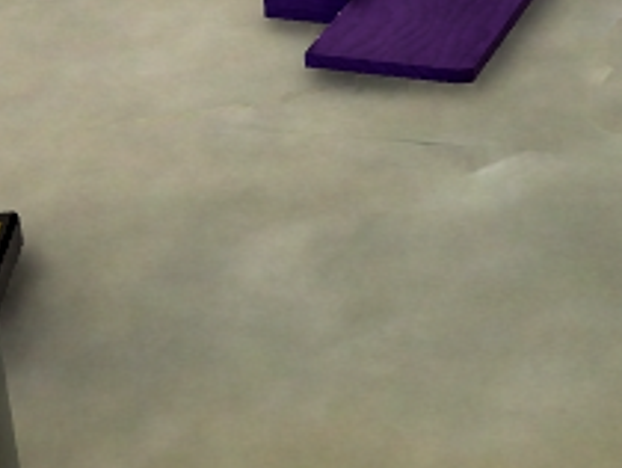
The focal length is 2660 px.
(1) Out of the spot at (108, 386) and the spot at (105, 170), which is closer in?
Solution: spot at (108, 386)
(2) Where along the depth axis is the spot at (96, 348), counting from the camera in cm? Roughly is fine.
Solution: 83
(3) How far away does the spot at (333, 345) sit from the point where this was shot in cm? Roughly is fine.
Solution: 82
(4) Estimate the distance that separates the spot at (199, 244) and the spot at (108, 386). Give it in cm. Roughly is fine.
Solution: 9
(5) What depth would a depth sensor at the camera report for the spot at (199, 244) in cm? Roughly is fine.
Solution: 89
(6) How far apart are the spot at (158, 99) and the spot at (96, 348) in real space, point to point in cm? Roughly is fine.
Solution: 19
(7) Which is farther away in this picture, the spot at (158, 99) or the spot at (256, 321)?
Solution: spot at (158, 99)
